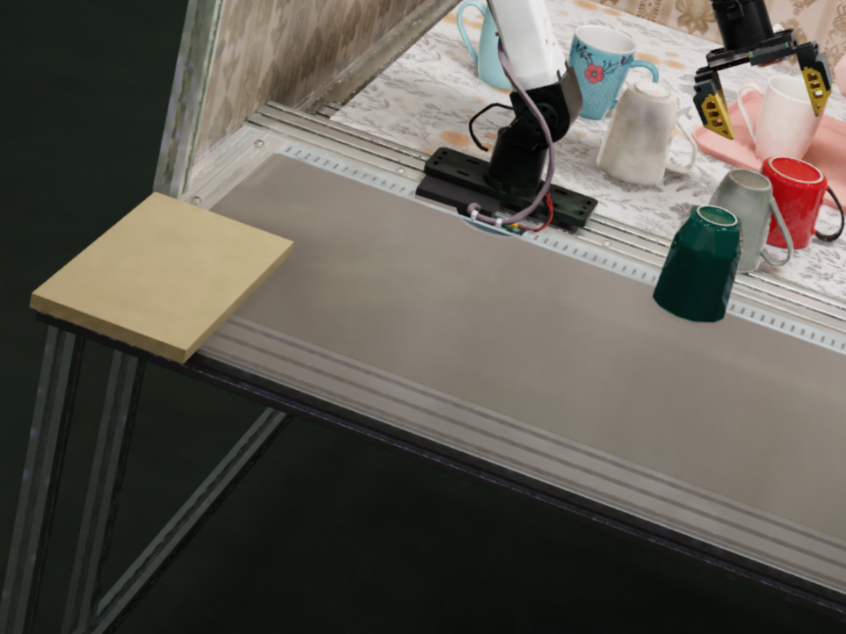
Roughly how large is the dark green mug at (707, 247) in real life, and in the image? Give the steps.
Actual span ~ 13.0 cm
Edge pixels: (683, 319), (721, 207)
Span in the image = sqrt((721 - 683)**2 + (319 - 207)**2) = 118 px
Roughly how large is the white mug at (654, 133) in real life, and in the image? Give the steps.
Actual span ~ 12.2 cm
Edge pixels: (638, 185), (669, 90)
Span in the image = sqrt((669 - 638)**2 + (185 - 90)**2) = 100 px
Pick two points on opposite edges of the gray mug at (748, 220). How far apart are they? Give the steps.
Actual span ~ 10.9 cm
Edge pixels: (730, 170), (762, 257)
Span in the image = sqrt((762 - 730)**2 + (257 - 170)**2) = 93 px
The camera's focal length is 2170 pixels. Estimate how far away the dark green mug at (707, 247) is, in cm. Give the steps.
Distance = focal length * actual span / span in the image = 2170 * 13.0 / 118 = 239.1 cm
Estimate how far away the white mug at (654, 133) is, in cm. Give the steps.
Distance = focal length * actual span / span in the image = 2170 * 12.2 / 100 = 264.7 cm
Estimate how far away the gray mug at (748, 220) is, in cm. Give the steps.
Distance = focal length * actual span / span in the image = 2170 * 10.9 / 93 = 254.3 cm
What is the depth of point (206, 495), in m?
2.89
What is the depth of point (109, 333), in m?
2.04
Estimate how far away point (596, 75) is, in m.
2.76
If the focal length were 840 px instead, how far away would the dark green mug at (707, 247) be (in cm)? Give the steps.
Distance = focal length * actual span / span in the image = 840 * 13.0 / 118 = 92.5 cm
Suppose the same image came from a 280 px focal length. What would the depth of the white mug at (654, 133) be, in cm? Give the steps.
Distance = focal length * actual span / span in the image = 280 * 12.2 / 100 = 34.2 cm
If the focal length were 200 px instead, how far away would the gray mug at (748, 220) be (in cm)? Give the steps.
Distance = focal length * actual span / span in the image = 200 * 10.9 / 93 = 23.4 cm
